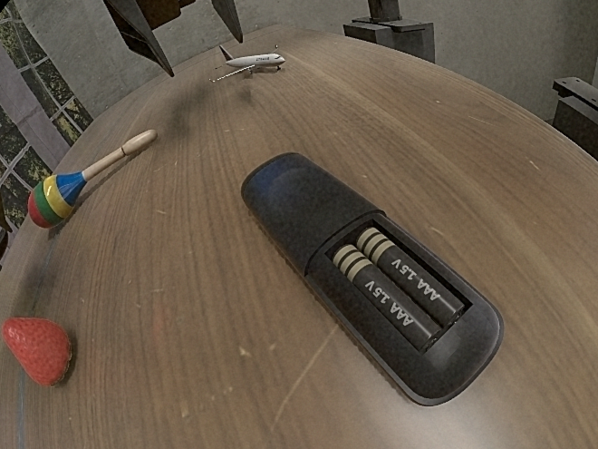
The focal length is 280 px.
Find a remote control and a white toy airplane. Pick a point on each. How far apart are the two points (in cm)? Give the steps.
Remote control: pixel (294, 212), depth ≈ 11.0 cm
White toy airplane: pixel (253, 64), depth ≈ 31.2 cm
Difference across the image ≈ 25.3 cm
Depth difference = 31.2 − 11.0 = 20.2 cm
Straight-line distance = √(difference across the image² + depth difference²) = √(25.3² + 20.2²) = 32.4 cm
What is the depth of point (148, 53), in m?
0.166
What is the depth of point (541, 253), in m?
0.096
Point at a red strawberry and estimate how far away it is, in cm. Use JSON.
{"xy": [40, 358], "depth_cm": 8.6}
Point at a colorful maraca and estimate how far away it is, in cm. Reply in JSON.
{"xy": [61, 196], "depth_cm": 20.2}
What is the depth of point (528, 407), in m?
0.065
